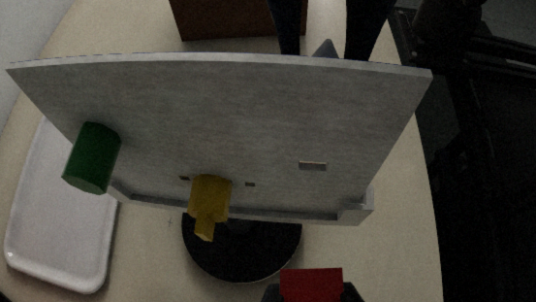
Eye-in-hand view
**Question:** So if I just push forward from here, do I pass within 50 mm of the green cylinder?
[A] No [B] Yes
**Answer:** [A]

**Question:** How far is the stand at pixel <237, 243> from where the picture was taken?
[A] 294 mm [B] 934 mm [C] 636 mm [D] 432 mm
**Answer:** [A]

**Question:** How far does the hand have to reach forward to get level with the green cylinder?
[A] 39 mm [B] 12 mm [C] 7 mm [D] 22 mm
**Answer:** [A]

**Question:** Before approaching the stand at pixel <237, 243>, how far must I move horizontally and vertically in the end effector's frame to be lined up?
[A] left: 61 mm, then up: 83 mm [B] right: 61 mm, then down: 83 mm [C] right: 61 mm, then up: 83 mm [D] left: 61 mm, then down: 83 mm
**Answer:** [D]

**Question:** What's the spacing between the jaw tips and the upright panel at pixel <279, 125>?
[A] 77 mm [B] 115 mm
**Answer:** [A]

